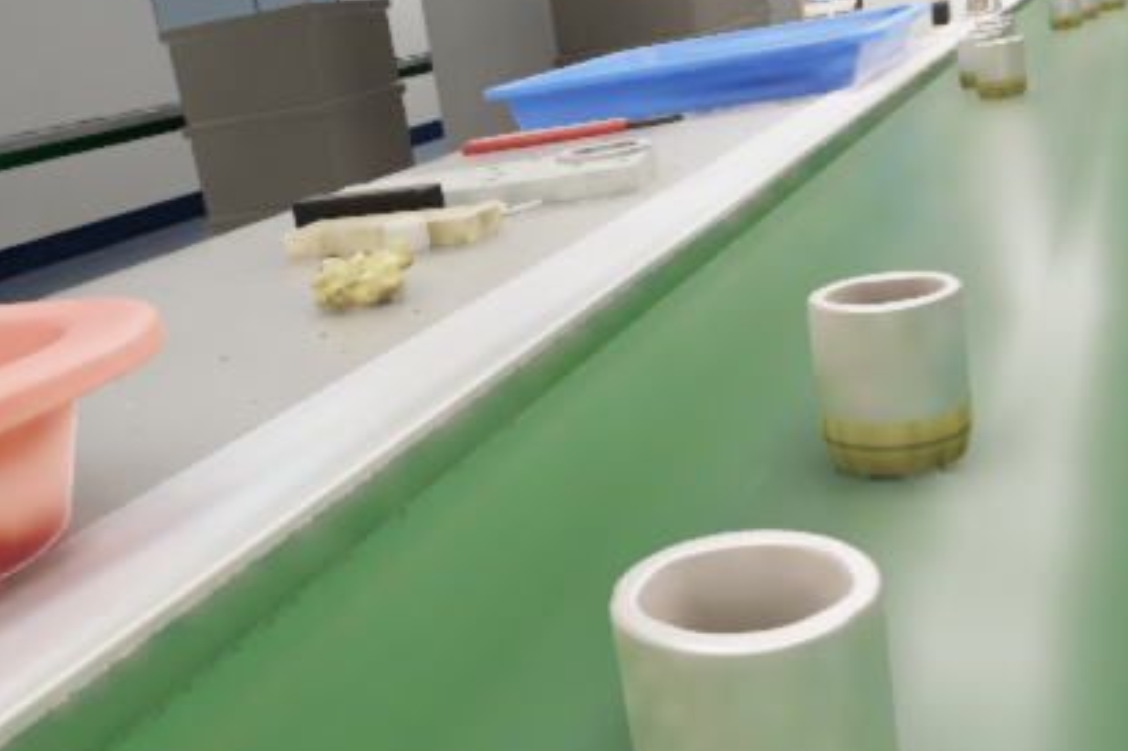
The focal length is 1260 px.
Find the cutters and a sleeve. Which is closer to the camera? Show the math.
Cutters: pixel (505, 141), depth ≈ 76.6 cm
Sleeve: pixel (915, 335), depth ≈ 20.9 cm
Depths: 20.9 < 76.6
Answer: sleeve
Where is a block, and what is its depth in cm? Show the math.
Pixel: (338, 217)
Edges: (282, 234), (500, 209)
Size in the image = sqrt((500 - 282)^2 + (234 - 209)^2) = 219 px
True size ≈ 8.9 cm
Distance = focal length * true size / size in the image = 1260 * 8.9 / 219 = 51.2 cm
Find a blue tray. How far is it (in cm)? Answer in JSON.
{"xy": [609, 78], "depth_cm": 79.2}
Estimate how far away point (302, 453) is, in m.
0.247
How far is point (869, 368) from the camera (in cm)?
21.2
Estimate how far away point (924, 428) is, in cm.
21.3
